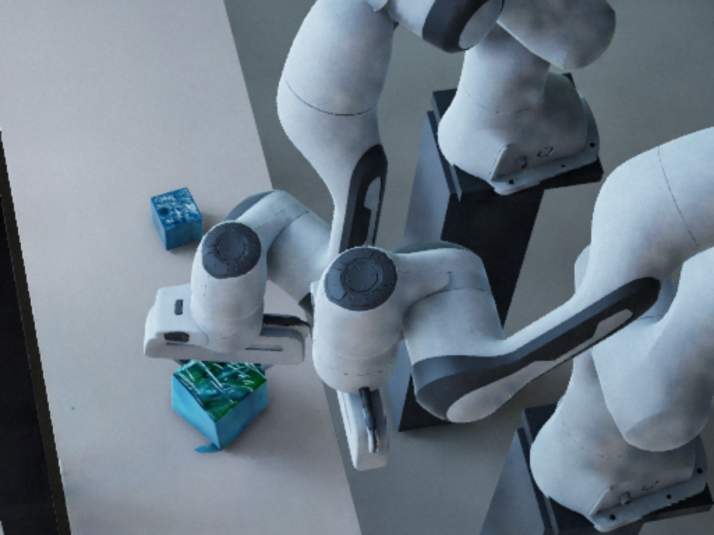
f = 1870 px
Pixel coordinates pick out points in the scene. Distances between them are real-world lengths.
Report the point-to-point distance between pixel (371,243) and pixel (368,456). Reply in plain English.
My estimate is 0.3 m.
In terms of distance to the camera, which is greater: pixel (670,73) or pixel (297,349)? Reply in plain English.
Pixel (670,73) is deeper.
Could you check which is nearer to the camera, pixel (695,43) or pixel (371,243)? Reply in plain English.
Pixel (371,243), I think.
Distance of pixel (538,94) from the lens? Reply in plain English.
I'd say 2.4 m.
